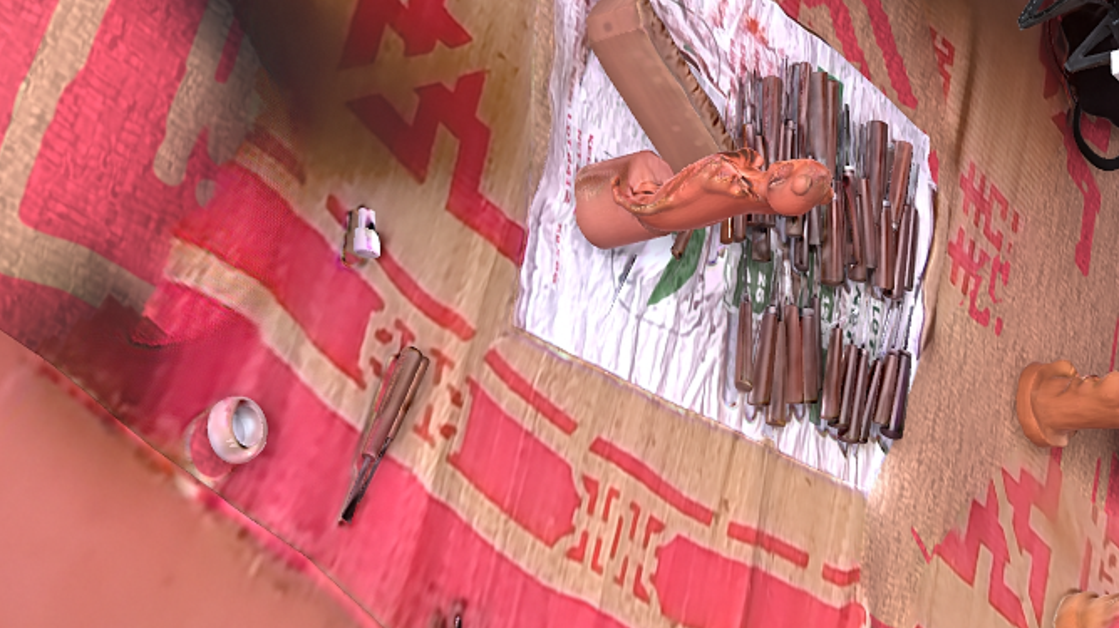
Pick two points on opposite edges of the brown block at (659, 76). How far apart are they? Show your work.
Actual size: about 7.4 cm
Opposite edges: (622, 98), (685, 61)
Size in the image = sqrt((685 - 622)^2 + (98 - 61)^2) = 73 px
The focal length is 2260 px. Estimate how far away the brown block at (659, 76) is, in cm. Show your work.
Distance from the camera = focal length * actual size / size in the image = 2260 * 7.4 / 73 = 229.1 cm
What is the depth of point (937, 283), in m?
2.617
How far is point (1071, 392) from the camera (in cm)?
274.6
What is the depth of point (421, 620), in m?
1.901
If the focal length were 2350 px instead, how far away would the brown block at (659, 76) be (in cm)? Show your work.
Distance from the camera = focal length * actual size / size in the image = 2350 * 7.4 / 73 = 238.2 cm
